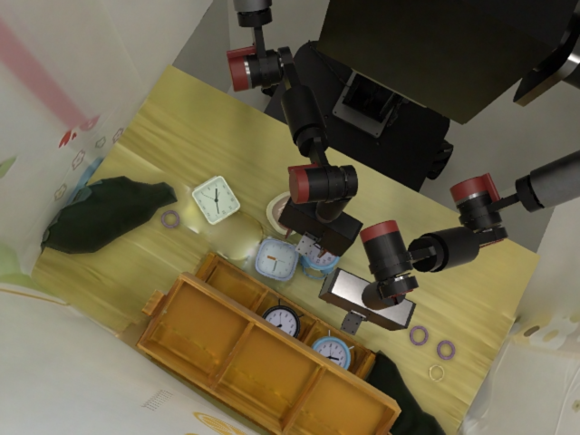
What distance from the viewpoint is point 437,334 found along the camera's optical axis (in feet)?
4.132

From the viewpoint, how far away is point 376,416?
2.884 feet

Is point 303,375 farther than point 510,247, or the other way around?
point 510,247

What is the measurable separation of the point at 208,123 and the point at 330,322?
1.755ft

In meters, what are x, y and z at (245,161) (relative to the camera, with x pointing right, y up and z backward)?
(-0.104, 0.129, -1.286)

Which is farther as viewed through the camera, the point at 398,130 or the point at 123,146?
the point at 398,130

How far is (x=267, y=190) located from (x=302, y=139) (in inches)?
15.70

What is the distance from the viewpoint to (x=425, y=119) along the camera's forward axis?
179.8 centimetres

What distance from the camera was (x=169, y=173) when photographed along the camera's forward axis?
1268mm

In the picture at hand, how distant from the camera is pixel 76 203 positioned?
1176 millimetres

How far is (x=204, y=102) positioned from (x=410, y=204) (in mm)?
540

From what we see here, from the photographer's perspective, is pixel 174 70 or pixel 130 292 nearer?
pixel 130 292

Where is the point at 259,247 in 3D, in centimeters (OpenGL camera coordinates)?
(-6.7, -6.7, -122.0)

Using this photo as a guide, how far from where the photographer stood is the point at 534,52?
709 mm

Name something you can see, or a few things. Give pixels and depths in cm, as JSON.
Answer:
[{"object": "dark cloth", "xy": [83, 217], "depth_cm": 116.4}, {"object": "light blue square alarm clock", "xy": [277, 253], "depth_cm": 122.8}, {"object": "white square alarm clock", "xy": [219, 207], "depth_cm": 123.8}]

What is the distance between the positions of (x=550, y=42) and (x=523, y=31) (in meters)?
0.036

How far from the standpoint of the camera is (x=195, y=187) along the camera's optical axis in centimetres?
126.8

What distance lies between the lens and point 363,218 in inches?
50.69
